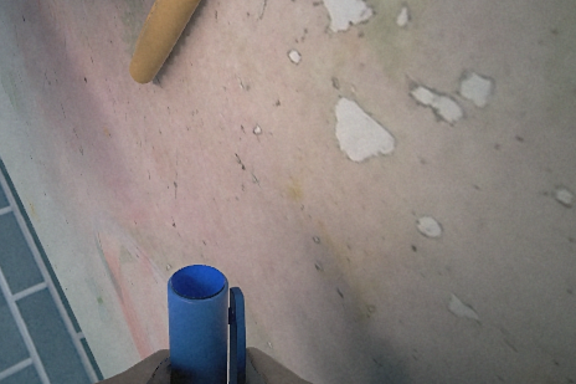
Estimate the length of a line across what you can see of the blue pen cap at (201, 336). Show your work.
Real span: about 1.8 cm
Edge pixels: (169, 336), (245, 336)
Span in pixels = 245 - 169 = 76 px
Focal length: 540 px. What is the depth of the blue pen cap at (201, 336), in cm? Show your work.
Distance from the camera = focal length * real span / span in pixels = 540 * 1.8 / 76 = 12.8 cm
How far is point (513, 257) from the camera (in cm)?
12.8
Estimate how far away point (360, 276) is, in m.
0.17
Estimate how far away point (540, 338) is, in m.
0.13
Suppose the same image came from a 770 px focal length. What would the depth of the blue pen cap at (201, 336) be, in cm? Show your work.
Distance from the camera = focal length * real span / span in pixels = 770 * 1.8 / 76 = 18.2 cm
